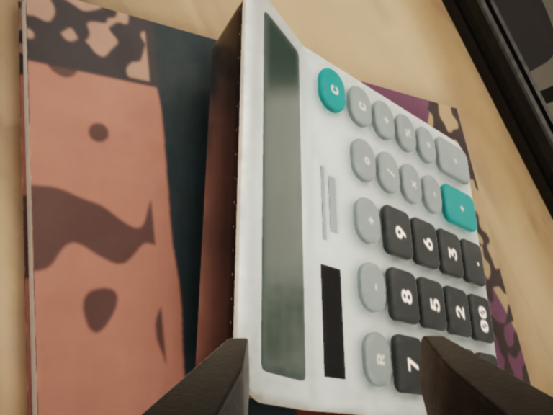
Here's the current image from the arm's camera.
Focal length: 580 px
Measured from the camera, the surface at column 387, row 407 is 17.2 centimetres away.
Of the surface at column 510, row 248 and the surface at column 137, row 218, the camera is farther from the surface at column 510, row 248.
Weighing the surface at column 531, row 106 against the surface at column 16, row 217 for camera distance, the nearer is the surface at column 16, row 217.
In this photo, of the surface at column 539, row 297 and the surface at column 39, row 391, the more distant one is the surface at column 539, row 297.
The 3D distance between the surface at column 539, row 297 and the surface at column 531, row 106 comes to 10.9 centimetres.
